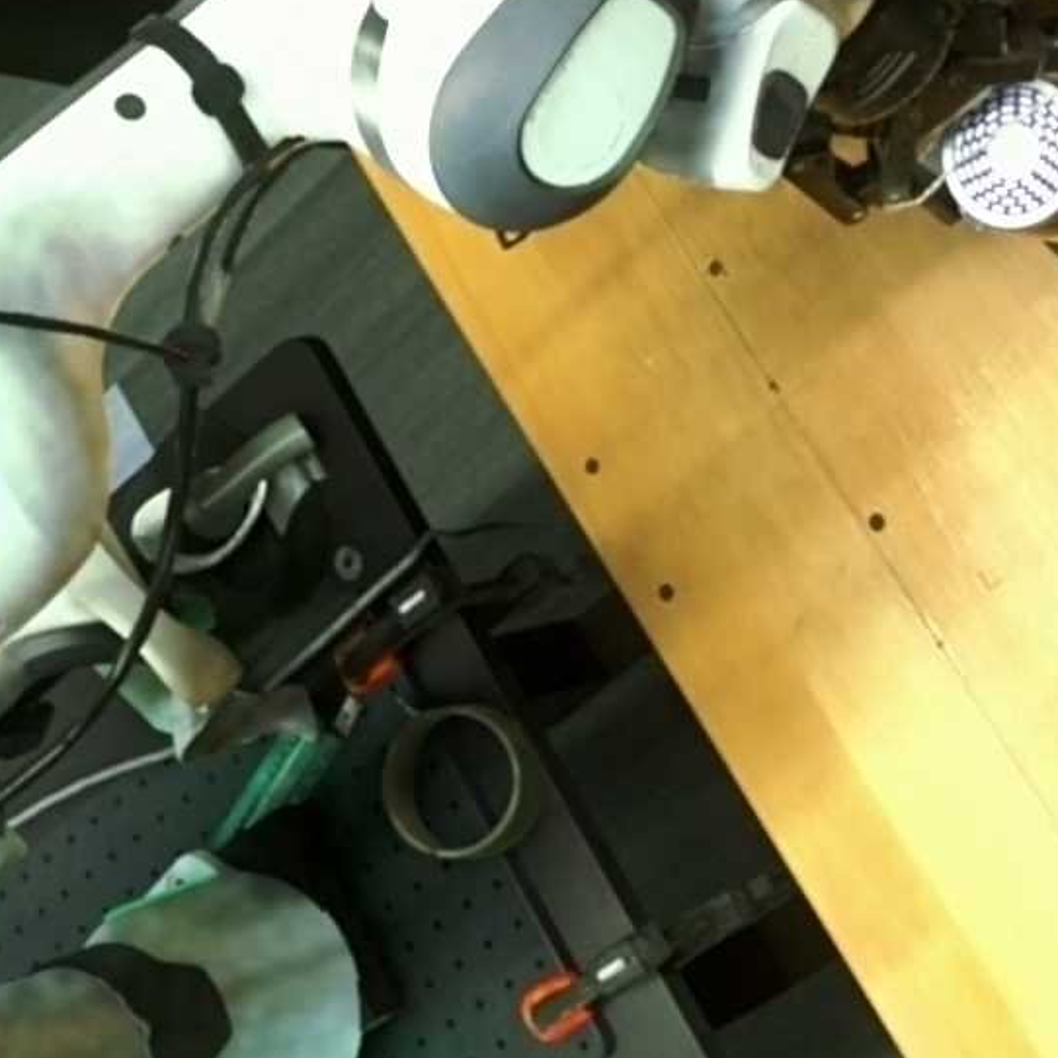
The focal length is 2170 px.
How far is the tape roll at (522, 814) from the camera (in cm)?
121.3
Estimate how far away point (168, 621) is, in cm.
112.9
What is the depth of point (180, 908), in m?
1.198
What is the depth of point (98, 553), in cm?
112.5
